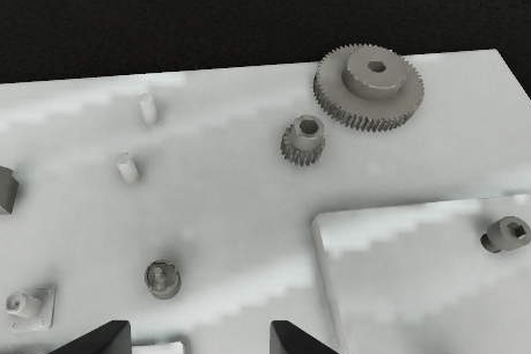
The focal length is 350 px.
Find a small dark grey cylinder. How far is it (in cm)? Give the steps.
Pixel: (167, 279)
Edge pixels: (148, 287), (178, 272)
Apparent span = sqrt((178 - 148)^2 + (287 - 272)^2) = 34 px
Physical span: about 1.4 cm
Depth = focal length * physical span / apparent span = 350 * 1.4 / 34 = 14.4 cm
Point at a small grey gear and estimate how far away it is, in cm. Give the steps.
Pixel: (301, 150)
Edge pixels: (295, 163), (313, 115)
Apparent span = sqrt((313 - 295)^2 + (163 - 115)^2) = 51 px
Physical span: about 2.6 cm
Depth = focal length * physical span / apparent span = 350 * 2.6 / 51 = 17.8 cm
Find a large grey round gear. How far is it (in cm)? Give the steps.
Pixel: (354, 81)
Edge pixels: (317, 71), (419, 105)
Apparent span = sqrt((419 - 317)^2 + (105 - 71)^2) = 108 px
Physical span: about 6.1 cm
Depth = focal length * physical span / apparent span = 350 * 6.1 / 108 = 19.8 cm
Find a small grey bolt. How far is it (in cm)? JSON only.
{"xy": [515, 236], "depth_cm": 14.5}
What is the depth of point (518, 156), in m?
0.192
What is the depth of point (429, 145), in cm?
19.6
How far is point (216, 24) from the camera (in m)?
0.253
